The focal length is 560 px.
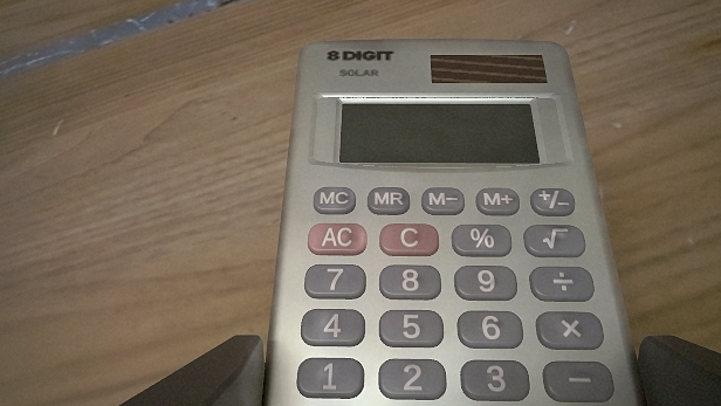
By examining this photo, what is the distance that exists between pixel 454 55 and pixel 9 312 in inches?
6.91

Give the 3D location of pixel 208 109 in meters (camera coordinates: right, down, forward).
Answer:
(-0.064, -0.040, 0.240)

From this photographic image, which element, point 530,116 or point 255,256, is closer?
point 530,116

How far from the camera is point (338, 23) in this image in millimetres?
258

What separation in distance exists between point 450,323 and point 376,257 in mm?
16

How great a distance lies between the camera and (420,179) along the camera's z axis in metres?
0.102

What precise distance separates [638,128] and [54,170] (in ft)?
0.744

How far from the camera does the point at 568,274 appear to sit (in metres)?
0.090

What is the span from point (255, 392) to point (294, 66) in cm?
18.8

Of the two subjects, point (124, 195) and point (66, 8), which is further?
point (66, 8)

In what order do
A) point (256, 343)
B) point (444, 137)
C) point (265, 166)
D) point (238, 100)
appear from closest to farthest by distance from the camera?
point (256, 343) → point (444, 137) → point (265, 166) → point (238, 100)

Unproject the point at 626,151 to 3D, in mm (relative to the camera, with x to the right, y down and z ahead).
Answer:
(86, -17, 182)

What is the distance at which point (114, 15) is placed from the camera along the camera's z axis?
306 mm

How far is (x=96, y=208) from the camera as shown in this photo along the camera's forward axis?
0.218 m

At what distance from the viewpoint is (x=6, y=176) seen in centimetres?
24.2

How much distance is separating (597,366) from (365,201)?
0.148ft

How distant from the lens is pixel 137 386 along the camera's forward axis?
0.552 feet

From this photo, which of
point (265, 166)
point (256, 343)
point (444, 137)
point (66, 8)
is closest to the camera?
point (256, 343)

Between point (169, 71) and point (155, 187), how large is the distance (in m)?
0.072

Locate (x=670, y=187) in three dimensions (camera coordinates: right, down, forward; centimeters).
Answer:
(9.4, -0.5, 17.0)

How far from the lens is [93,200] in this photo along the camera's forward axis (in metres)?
0.221

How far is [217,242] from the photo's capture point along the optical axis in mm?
195
